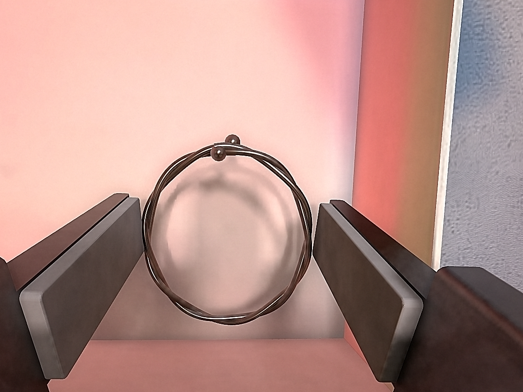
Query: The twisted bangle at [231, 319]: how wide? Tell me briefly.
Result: I'd say 5.3 centimeters.
